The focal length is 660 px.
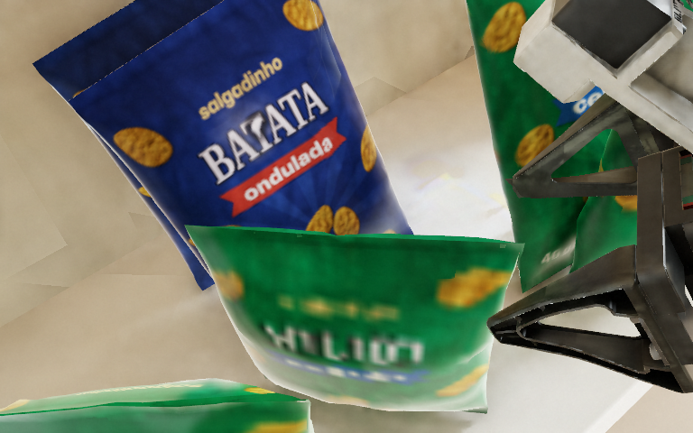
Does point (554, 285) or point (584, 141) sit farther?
point (584, 141)

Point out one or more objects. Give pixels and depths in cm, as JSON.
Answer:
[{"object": "green snack bag", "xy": [400, 301], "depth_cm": 30.6}]

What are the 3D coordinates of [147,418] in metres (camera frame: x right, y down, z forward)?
(-0.076, 0.078, 0.254)

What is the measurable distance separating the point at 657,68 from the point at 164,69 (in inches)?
11.02

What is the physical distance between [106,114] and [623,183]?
11.51 inches

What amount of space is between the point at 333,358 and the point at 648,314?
16.4 cm

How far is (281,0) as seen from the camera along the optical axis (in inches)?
16.98

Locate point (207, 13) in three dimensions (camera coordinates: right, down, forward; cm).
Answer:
(-8.7, -12.7, 41.2)

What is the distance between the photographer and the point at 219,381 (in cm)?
29.6

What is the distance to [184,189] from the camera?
0.415m

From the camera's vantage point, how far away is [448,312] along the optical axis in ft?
0.994

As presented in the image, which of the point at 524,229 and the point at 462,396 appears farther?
the point at 524,229

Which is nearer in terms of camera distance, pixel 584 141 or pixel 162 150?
pixel 584 141

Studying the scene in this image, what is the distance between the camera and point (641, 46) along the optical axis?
22.1 cm

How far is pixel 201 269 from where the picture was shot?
54.7 cm

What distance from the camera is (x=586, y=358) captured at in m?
0.270

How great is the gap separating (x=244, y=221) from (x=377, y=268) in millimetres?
156

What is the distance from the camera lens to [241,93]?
413 millimetres
